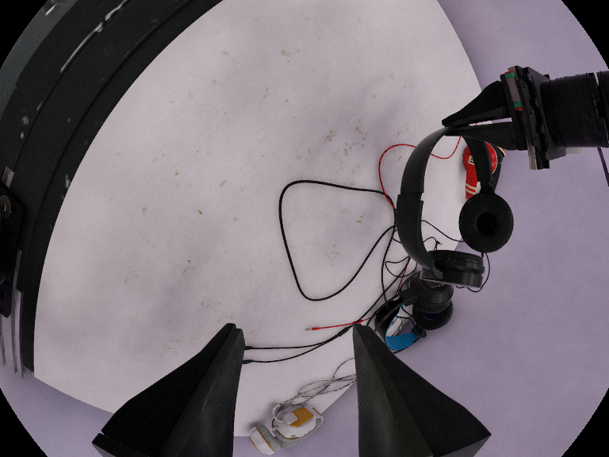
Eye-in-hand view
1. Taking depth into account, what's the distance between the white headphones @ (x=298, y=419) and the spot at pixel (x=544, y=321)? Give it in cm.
56.9 cm.
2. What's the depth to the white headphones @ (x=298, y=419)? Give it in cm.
39.9 cm.
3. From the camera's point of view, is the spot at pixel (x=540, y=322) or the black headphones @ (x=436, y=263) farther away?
The spot at pixel (x=540, y=322).
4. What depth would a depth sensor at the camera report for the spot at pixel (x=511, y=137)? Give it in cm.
12.1 cm.
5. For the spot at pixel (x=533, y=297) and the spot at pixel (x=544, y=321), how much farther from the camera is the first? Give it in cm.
4.8 cm.
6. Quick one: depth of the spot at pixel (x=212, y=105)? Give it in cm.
21.9 cm.
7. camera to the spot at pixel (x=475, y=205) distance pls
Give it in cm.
22.7 cm.
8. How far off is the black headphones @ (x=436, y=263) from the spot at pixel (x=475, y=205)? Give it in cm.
9.6 cm.
